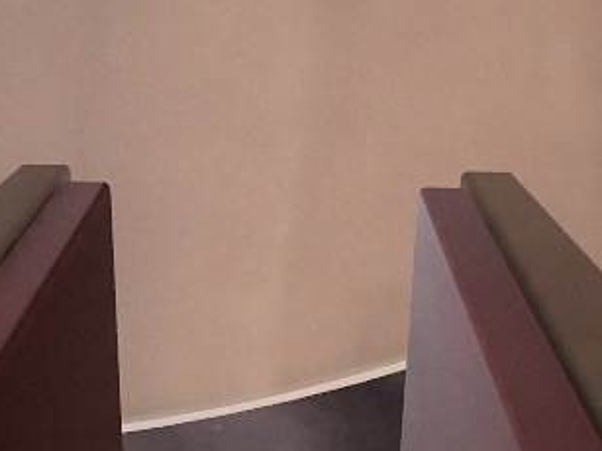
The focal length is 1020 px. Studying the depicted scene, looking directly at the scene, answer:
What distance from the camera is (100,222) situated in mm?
66

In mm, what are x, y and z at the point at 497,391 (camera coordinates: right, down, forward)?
(8, 7, 42)

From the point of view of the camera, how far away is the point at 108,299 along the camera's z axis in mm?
70

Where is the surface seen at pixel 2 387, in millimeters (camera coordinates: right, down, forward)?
(-13, 7, 44)

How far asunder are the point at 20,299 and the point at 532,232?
0.093ft

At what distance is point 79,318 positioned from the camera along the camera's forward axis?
0.060 metres

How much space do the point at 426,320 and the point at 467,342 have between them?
0.015m

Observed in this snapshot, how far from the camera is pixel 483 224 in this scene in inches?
2.44

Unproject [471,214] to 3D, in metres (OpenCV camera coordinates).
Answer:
(0.010, -0.001, 0.064)

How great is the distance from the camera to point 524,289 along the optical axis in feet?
0.168

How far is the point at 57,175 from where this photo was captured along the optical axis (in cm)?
6.8

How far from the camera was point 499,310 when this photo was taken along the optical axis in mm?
49

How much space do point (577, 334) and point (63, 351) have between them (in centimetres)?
2.7

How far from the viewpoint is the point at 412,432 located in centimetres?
6.9

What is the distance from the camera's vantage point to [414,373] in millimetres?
69

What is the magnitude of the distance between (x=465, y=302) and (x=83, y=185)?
29 millimetres
